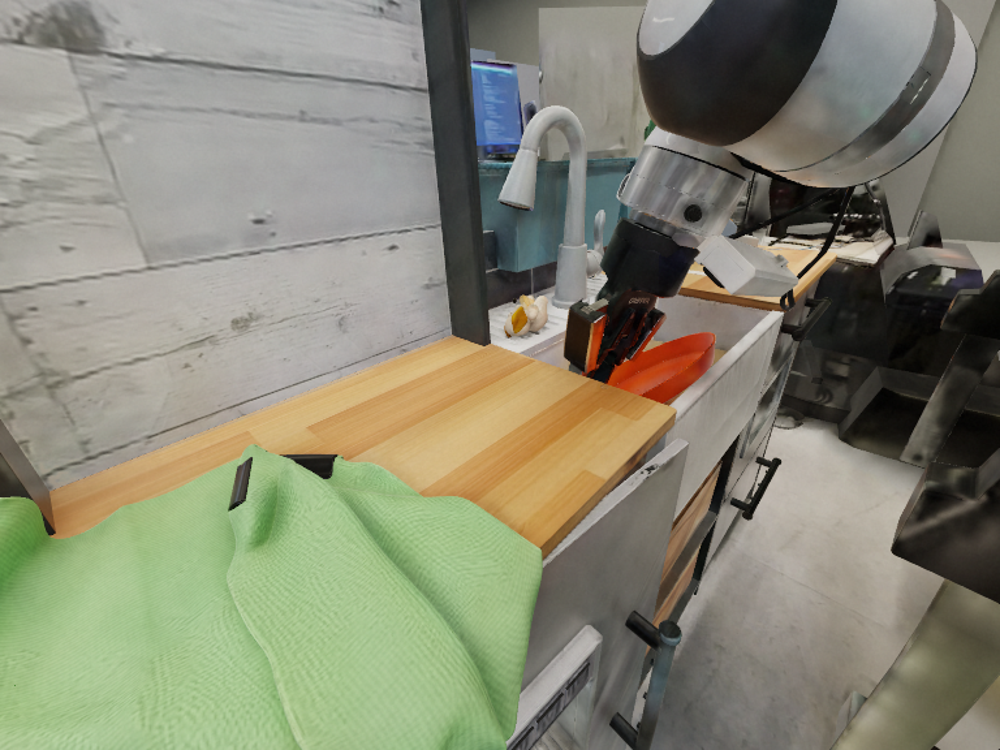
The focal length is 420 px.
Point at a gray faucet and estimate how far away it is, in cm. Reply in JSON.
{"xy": [516, 185], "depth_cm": 42.4}
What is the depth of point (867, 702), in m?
0.159
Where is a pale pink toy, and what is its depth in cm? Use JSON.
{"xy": [535, 318], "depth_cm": 44.7}
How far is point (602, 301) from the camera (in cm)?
36.7
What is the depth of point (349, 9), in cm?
30.7
